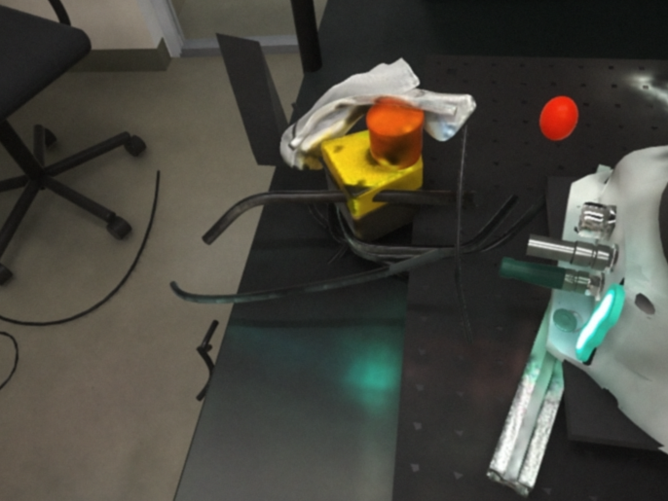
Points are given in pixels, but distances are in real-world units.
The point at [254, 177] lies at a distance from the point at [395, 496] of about 54.6 inches.
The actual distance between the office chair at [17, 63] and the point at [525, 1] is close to 43.8 inches.
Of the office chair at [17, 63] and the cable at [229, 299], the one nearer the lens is the cable.
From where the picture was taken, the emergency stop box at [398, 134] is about 14.7 inches away.
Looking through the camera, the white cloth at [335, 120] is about 16.6 inches away.
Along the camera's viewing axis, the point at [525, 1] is 25.8 inches out.
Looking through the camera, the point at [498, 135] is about 19.1 inches away.
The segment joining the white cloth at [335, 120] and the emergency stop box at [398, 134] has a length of 2.7 inches.
